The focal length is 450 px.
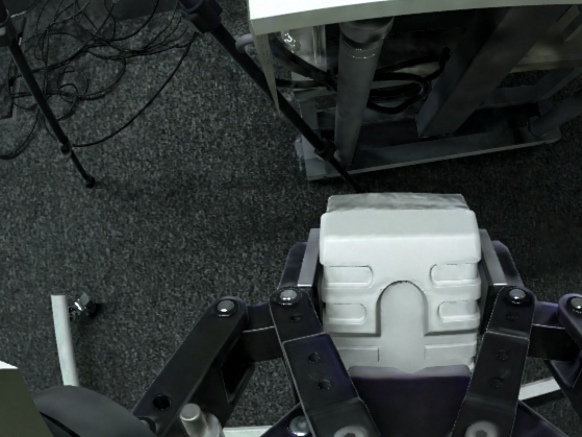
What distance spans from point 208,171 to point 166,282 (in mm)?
271

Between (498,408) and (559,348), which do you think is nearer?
(498,408)

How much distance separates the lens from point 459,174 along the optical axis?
968 millimetres

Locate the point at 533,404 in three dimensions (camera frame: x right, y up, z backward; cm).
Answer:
(54.6, -45.7, -90.4)

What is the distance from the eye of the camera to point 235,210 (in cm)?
101.6

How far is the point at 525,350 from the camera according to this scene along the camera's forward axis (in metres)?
0.098

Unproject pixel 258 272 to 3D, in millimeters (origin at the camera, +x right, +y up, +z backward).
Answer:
(-72, -119, -999)

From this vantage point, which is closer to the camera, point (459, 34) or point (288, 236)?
point (459, 34)

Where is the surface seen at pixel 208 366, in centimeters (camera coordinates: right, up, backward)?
(-2.2, -3.9, -11.5)

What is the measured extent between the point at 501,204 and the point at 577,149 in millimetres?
256

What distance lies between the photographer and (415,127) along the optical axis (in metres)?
0.954

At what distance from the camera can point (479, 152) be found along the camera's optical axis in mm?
944

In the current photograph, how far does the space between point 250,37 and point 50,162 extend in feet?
2.753

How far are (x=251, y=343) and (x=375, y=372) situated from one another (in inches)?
1.63

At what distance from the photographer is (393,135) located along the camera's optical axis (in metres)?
0.958

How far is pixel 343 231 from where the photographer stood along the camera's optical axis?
0.154 metres

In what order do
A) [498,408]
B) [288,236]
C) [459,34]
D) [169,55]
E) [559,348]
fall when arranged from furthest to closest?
[169,55], [288,236], [459,34], [559,348], [498,408]

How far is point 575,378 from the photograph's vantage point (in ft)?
0.370

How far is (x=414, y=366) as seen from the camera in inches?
5.93

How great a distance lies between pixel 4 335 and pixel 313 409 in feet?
4.217

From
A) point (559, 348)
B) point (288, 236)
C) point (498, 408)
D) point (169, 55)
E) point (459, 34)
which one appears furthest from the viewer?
point (169, 55)

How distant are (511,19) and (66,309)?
1005 mm
